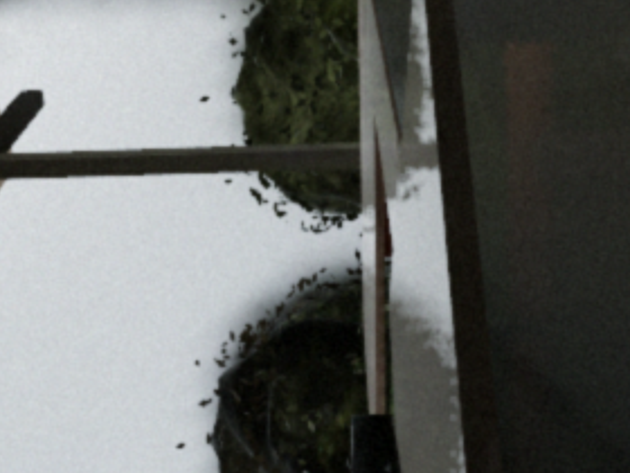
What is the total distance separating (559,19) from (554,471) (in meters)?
0.439

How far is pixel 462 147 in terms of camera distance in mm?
225

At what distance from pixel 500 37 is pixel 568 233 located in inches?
10.49

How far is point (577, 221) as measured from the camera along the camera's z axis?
377mm

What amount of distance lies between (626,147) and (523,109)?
0.225ft

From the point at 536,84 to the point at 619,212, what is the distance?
15.9 cm

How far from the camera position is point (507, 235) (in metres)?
0.372

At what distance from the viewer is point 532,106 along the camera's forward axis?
0.493 meters

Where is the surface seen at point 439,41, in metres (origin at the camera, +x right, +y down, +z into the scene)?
(0.030, -0.046, 0.236)

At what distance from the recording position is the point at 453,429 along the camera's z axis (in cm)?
19.5

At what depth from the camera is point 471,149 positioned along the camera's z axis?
0.450m

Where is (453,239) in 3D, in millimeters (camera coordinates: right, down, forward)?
(29, 1, 205)

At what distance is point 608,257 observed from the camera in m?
0.350

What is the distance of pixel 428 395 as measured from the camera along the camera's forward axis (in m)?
0.247

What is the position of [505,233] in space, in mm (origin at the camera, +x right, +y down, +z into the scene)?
(72, -1, 373)

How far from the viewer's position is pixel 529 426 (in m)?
0.268

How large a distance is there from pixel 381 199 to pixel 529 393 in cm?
48.7
